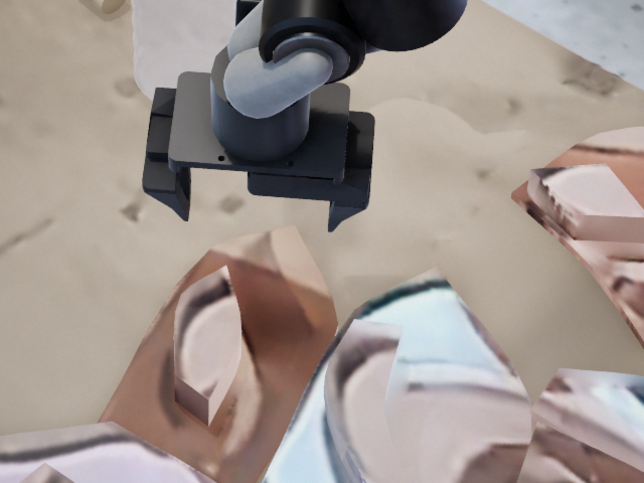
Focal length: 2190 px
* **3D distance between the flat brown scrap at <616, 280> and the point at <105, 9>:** 41 centimeters
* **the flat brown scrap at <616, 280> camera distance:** 139 centimeters
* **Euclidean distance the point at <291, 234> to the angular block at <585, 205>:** 19 centimeters
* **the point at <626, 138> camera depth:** 148 centimeters
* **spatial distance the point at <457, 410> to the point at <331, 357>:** 8 centimeters
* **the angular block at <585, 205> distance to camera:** 140 centimeters
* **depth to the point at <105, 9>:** 153 centimeters
